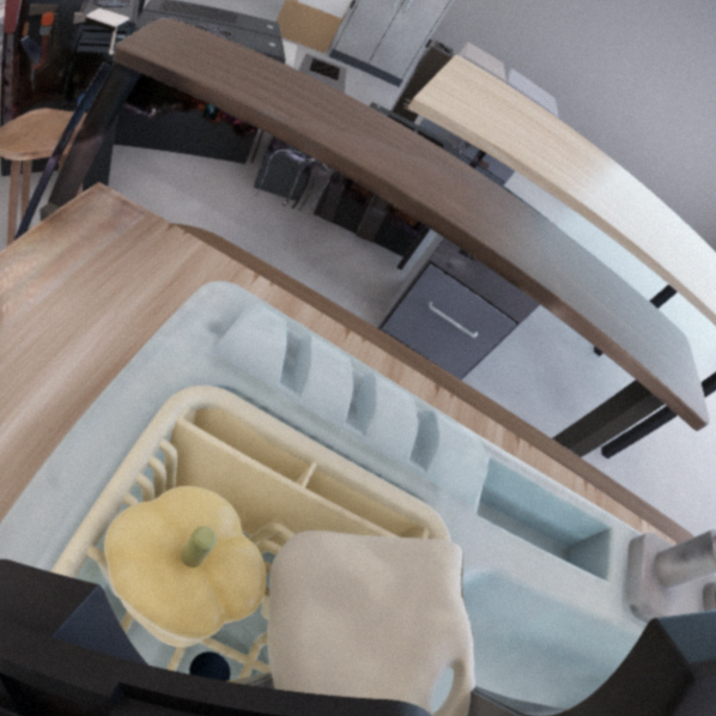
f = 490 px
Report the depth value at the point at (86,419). 6.3 inches
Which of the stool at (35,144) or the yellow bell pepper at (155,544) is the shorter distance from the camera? The yellow bell pepper
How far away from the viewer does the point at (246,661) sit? 6.8 inches
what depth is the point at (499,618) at 8.7 inches
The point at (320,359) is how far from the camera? 7.9 inches
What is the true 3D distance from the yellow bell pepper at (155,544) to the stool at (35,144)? 36.7 inches
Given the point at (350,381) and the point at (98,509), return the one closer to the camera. The point at (98,509)
